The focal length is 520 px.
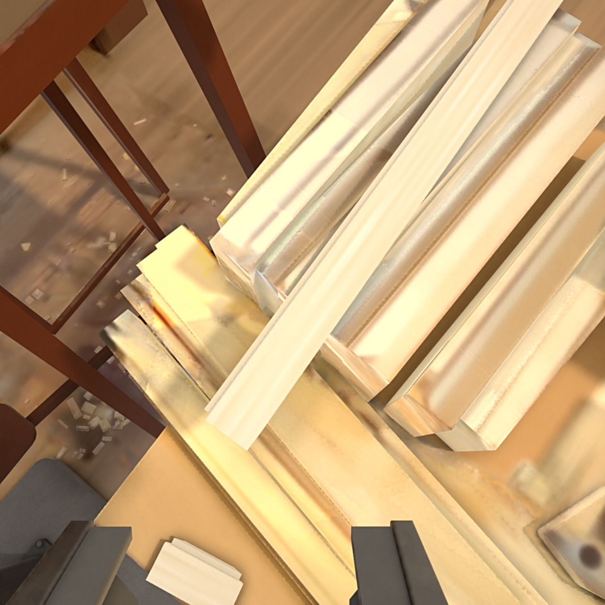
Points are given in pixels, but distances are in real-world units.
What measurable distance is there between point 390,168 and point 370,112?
0.147 ft

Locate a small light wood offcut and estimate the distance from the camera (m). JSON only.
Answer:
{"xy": [185, 579], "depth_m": 0.280}

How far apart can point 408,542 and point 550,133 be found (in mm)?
244

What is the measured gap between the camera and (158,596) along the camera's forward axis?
38.65 inches

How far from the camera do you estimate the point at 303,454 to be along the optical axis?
0.27m

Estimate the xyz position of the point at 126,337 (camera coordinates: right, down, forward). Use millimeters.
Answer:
(-101, 20, 301)

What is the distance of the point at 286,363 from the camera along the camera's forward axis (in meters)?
0.22

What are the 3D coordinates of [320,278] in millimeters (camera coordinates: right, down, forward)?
(8, -11, 226)

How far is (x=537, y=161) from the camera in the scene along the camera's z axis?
0.26 meters

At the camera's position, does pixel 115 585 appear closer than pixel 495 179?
Yes

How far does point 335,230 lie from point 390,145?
6.3cm

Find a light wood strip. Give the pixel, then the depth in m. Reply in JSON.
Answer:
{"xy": [246, 411], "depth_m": 0.210}

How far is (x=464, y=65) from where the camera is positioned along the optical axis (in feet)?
0.86

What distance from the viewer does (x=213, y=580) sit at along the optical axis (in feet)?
0.92

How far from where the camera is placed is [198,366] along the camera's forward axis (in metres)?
0.29

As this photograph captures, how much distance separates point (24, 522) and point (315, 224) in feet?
3.47

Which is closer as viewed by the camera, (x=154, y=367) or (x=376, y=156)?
(x=376, y=156)

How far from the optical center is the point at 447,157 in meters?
0.24
